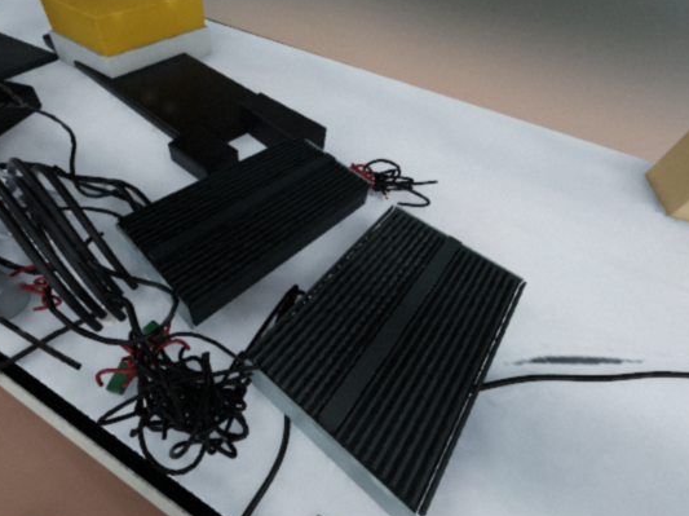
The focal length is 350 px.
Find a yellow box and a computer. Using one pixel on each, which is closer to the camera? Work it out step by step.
Yellow box: pixel (168, 10), depth ≈ 57.9 cm
Computer: pixel (378, 347), depth ≈ 27.2 cm
Compare the depths: 27.2 < 57.9
Closer: computer
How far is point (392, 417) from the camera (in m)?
0.24
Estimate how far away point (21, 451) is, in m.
0.24
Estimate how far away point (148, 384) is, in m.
0.25
